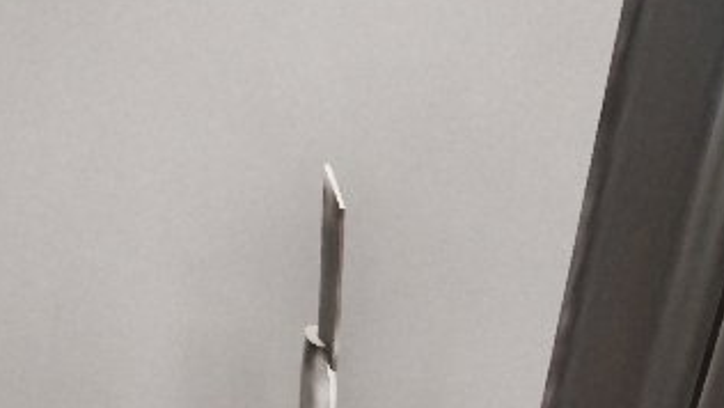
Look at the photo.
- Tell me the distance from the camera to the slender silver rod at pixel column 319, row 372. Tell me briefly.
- Looks like 77 millimeters.
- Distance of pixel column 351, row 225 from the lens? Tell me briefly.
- Somewhere near 125 millimeters.
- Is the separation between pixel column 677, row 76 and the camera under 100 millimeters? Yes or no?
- No.
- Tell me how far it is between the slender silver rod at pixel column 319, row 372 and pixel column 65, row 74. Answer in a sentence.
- I get 75 millimeters.
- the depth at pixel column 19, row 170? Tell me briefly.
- Estimated at 121 millimeters.
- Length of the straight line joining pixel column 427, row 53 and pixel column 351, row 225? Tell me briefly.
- Straight line: 34 millimeters.
